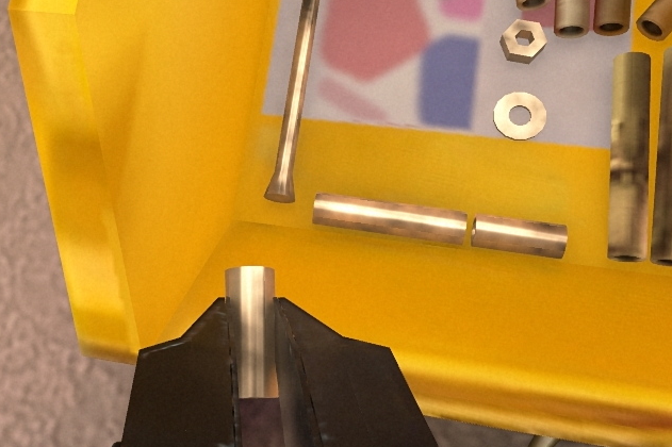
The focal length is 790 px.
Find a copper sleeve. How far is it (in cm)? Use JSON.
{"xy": [353, 217], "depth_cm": 19.7}
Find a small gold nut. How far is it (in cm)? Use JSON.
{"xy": [514, 53], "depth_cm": 20.4}
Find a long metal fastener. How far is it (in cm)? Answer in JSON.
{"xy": [302, 58], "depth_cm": 21.2}
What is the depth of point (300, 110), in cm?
21.0
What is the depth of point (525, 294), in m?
0.179
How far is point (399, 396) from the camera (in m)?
0.086
